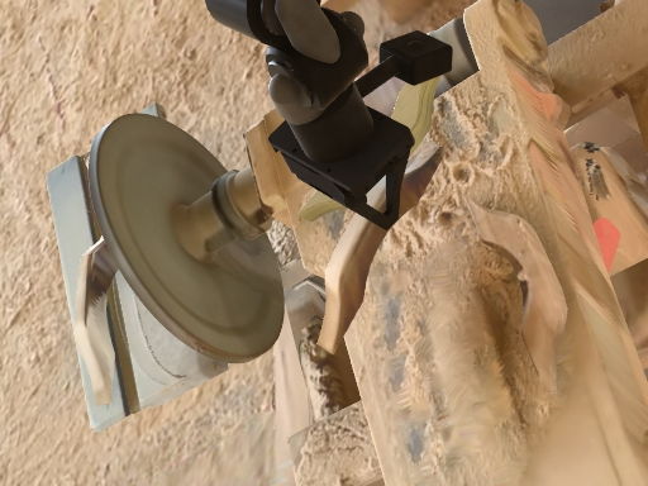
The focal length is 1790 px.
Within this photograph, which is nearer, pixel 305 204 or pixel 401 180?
pixel 401 180

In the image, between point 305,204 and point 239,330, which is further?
point 239,330

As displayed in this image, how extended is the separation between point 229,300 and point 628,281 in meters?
0.37

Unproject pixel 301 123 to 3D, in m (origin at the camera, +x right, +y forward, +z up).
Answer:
(-0.016, 1.289, 0.086)

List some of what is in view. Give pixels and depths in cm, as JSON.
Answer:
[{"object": "grey sanding disc", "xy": [225, 315], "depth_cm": 166.6}]

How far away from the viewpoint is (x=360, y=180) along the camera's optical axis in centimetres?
129.8

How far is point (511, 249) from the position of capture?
1.39m

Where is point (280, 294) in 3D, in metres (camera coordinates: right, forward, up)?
(-0.043, 1.760, -0.050)

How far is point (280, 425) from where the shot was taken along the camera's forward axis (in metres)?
2.69

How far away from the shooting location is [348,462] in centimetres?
171.0

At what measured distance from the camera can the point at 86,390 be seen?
5.636 ft

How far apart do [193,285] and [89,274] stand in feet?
0.40

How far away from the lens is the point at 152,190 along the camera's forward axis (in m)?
1.67

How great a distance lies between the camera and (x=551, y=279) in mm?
1367

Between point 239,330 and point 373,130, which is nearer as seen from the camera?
point 373,130

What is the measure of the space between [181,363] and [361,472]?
0.20m

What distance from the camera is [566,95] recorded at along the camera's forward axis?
1.69m

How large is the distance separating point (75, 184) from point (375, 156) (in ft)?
1.91
